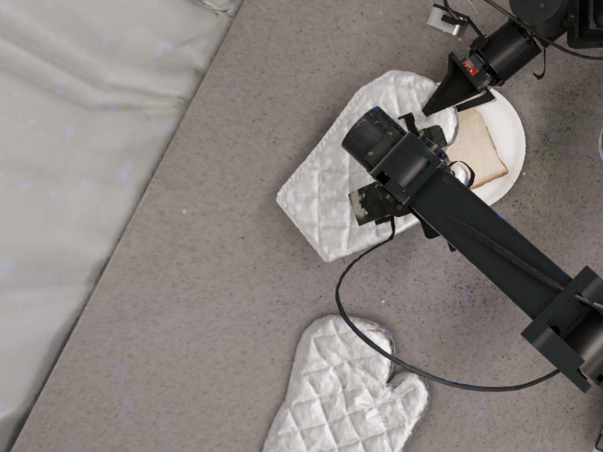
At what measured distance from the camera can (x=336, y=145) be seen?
53.05 inches

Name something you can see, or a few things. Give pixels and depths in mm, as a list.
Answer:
- silver oven mitt [338, 398]: 1457 mm

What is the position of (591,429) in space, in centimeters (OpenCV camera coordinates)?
(39.6, 27.9, 141.6)

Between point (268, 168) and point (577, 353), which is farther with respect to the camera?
point (268, 168)

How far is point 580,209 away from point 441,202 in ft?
1.597

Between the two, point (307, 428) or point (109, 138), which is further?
point (307, 428)

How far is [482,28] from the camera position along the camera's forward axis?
1.478 m

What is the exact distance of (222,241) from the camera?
152.3cm

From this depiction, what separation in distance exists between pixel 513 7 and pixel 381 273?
443 mm

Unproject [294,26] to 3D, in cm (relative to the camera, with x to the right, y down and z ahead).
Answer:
(-1.0, -28.9, 152.6)

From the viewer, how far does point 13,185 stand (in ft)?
3.867

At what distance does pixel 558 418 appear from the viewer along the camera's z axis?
1.425 m

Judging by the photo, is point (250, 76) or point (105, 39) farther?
point (250, 76)

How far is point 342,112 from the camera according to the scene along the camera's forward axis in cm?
135.0

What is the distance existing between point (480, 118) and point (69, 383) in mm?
708

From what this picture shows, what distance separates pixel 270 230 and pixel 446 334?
11.49 inches

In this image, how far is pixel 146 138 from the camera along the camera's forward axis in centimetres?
147.6

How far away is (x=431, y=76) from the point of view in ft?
4.876
